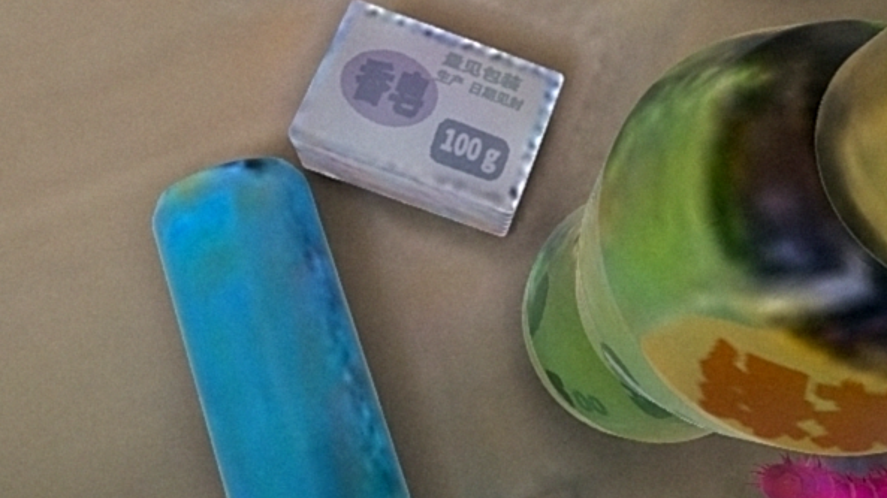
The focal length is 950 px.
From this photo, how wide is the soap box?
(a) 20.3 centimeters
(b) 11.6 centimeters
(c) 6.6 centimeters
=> c
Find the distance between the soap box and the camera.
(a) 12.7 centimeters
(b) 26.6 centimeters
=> b
